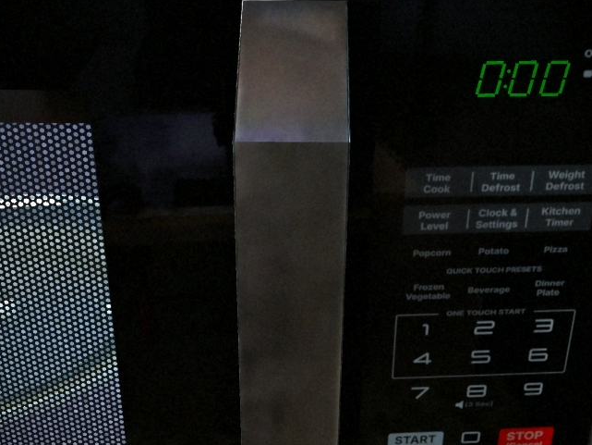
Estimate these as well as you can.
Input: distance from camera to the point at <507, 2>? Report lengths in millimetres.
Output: About 205 mm
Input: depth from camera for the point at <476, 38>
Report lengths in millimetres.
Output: About 209 mm
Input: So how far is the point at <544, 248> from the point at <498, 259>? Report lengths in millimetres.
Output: About 15 mm
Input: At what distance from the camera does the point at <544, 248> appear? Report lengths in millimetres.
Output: About 238 mm
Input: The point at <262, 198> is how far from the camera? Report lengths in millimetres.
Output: About 158 mm
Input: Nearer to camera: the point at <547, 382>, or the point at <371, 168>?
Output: The point at <371, 168>
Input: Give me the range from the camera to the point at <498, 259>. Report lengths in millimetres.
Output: About 238 mm
